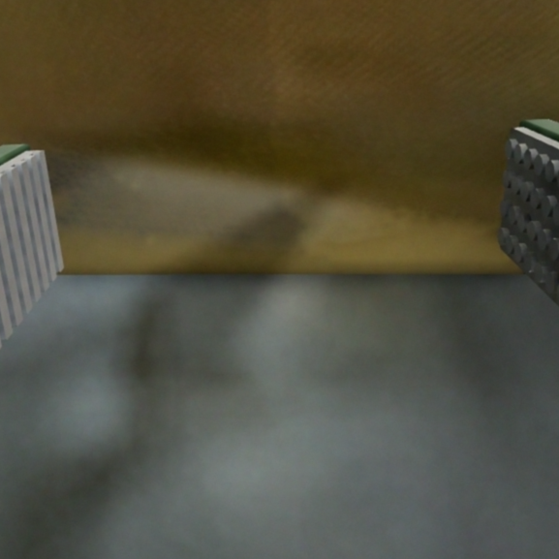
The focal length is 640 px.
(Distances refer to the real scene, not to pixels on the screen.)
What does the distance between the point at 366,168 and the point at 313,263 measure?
0.137 ft

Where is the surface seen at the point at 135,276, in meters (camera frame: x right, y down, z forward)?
(-0.044, -0.001, 0.194)

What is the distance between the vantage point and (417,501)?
0.157 m

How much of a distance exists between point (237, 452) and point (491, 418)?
6.6 centimetres

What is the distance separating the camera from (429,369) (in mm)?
175

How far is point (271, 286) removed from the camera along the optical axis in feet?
0.626

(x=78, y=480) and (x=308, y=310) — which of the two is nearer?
(x=78, y=480)

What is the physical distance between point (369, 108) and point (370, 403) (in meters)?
0.077

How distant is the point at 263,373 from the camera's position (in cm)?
17.6

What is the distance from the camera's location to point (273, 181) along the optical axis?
158 mm

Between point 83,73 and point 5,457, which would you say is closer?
point 83,73

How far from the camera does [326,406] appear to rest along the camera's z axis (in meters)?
0.170

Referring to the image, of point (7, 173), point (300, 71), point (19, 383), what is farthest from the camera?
point (19, 383)

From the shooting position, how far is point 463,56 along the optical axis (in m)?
0.127

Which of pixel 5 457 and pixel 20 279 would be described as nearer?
pixel 20 279

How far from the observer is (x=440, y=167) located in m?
0.153

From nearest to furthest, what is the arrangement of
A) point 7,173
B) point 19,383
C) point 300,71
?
point 7,173, point 300,71, point 19,383

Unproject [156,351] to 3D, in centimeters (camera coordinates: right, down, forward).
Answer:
(-3.5, 2.0, 18.0)

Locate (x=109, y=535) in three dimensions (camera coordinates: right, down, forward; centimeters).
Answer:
(-4.1, 6.1, 15.4)

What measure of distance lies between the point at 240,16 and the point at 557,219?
0.069m

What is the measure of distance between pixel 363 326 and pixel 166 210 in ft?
0.212

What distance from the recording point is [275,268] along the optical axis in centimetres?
19.0

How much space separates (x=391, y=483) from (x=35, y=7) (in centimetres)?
13.2
